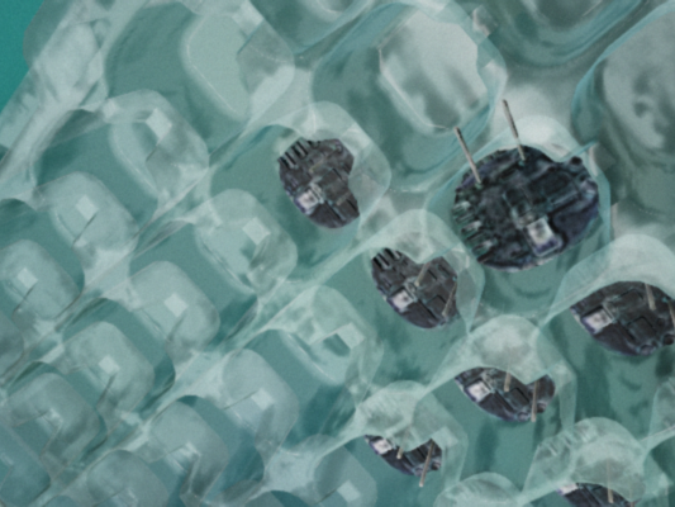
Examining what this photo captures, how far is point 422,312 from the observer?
178 millimetres

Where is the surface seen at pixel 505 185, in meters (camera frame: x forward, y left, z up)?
(0.137, -0.030, 0.012)

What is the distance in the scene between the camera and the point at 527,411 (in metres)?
0.18

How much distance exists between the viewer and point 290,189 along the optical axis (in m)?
0.18

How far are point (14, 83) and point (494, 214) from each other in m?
0.13

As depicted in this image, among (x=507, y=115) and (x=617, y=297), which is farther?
(x=617, y=297)

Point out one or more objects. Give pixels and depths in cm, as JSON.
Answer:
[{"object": "circuit board", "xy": [523, 211], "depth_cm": 13.4}]

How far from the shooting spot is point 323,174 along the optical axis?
17.2 centimetres

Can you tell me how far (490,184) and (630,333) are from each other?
1.98 inches

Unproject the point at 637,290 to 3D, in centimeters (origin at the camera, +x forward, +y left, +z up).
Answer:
(15.7, -6.0, -0.8)

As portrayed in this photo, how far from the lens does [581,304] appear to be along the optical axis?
163 mm

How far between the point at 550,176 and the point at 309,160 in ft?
0.19

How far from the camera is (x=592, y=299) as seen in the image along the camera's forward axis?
16.2cm

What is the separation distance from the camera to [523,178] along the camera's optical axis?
0.14 metres

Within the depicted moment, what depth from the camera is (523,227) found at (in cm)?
13.3

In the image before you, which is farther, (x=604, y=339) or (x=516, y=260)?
(x=604, y=339)

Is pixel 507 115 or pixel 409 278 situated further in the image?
pixel 409 278

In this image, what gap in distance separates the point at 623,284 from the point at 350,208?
0.06 meters
